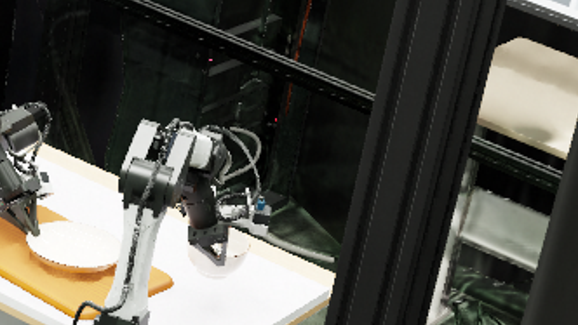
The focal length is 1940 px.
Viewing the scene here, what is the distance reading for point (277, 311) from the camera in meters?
3.568

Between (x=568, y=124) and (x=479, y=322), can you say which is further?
(x=479, y=322)

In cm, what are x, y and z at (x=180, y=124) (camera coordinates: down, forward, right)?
(-6.1, 311.9, -17.4)

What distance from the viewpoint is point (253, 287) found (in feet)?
11.942

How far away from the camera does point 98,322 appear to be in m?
3.150

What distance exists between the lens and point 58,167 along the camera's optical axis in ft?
12.966

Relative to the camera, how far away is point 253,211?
11.047 ft

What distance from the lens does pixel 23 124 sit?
3581 millimetres

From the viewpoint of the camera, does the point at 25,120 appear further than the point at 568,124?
No

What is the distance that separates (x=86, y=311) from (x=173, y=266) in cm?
29.2

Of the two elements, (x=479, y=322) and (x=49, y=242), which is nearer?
(x=49, y=242)

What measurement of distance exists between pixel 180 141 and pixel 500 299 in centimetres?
228.1

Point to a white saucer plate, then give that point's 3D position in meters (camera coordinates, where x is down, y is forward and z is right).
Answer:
(58, 251), at (0.164, 3.588, -0.426)

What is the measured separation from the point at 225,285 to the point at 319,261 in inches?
64.58

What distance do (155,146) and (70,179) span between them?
2.800 feet

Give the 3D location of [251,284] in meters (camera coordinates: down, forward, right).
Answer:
(0.229, 3.651, -0.071)

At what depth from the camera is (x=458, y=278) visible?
5260mm

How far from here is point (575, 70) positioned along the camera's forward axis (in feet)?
15.746
